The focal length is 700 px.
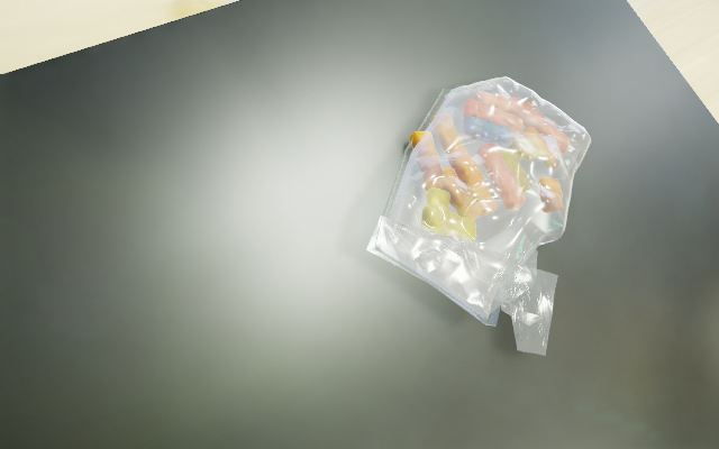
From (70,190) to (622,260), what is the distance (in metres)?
0.280

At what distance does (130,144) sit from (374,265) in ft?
0.394

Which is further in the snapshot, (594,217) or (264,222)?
(594,217)

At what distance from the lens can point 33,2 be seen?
1.106m

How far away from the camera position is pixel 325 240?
31.8cm

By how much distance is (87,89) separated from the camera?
0.302 meters

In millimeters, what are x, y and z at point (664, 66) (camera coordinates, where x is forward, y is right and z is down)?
(456, 199, -103)

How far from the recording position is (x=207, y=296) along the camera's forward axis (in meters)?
0.288

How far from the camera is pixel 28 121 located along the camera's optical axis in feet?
0.942

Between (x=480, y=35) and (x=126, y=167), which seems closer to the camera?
(x=126, y=167)

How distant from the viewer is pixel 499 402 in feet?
1.051

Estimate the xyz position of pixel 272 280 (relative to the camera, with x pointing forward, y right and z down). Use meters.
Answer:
(0.301, -0.038, 0.024)

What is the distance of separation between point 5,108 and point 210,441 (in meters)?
0.159

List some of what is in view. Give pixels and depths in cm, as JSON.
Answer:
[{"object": "clear plastic packet", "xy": [436, 222], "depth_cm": 32.2}]

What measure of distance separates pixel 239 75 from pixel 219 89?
13 mm

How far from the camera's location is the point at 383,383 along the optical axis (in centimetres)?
30.3

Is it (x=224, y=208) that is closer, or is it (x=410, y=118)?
(x=224, y=208)

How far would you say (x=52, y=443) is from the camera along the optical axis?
0.813ft
